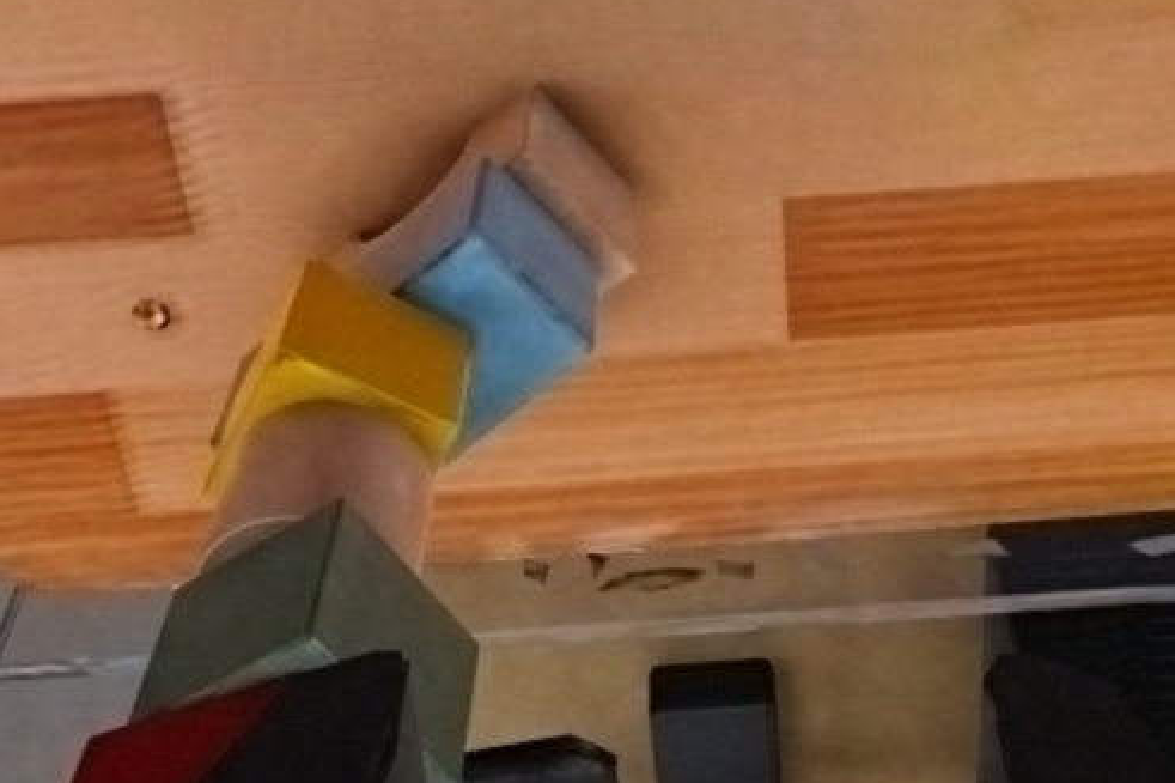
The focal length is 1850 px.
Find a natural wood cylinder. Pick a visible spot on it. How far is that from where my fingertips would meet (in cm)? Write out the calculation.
Where the fingertips would meet: pixel (702, 753), depth: about 17.9 cm
Natural wood cylinder: pixel (388, 489), depth: about 25.4 cm
Ahead = object depth - fingertip depth = 25.4 - 17.9 = 7.5 cm
Right of the fingertips: about -4.5 cm
Down from the fingertips: about -2.5 cm
Straight-line distance = sqrt(ahead^2 + right^2 + down^2) = sqrt(7.5^2 + (-4.5)^2 + (-2.5)^2) = 9.1 cm
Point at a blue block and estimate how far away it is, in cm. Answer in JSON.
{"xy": [542, 302], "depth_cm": 29.1}
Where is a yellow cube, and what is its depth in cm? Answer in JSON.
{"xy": [305, 346], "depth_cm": 26.4}
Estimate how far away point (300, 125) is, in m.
0.33
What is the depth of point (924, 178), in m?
0.35
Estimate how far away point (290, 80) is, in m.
0.33
